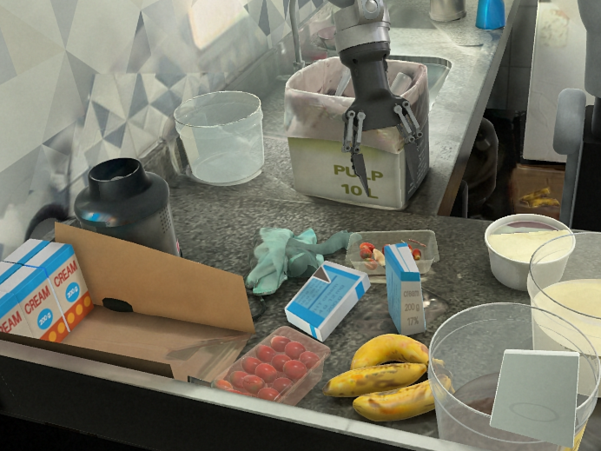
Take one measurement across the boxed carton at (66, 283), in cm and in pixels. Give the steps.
Real size: about 12.9 cm
Edges: (43, 248), (87, 314)
Apparent size = sqrt((87 - 43)^2 + (314 - 248)^2) = 79 px
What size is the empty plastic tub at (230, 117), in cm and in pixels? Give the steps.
Real size: about 16.6 cm
Edges: (182, 145), (262, 129)
Apparent size = sqrt((262 - 182)^2 + (145 - 129)^2) = 82 px
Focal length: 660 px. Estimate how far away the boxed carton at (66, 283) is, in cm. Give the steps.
Distance = focal length * real size / apparent size = 660 * 12.9 / 79 = 107.8 cm
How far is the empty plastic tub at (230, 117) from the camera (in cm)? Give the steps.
Distance = focal length * real size / apparent size = 660 * 16.6 / 82 = 133.6 cm
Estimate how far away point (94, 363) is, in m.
0.796
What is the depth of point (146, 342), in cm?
98.0
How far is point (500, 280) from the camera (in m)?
1.043
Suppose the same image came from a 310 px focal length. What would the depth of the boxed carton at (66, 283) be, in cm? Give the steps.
Distance = focal length * real size / apparent size = 310 * 12.9 / 79 = 50.6 cm
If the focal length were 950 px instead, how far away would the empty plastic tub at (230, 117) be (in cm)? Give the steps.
Distance = focal length * real size / apparent size = 950 * 16.6 / 82 = 192.3 cm
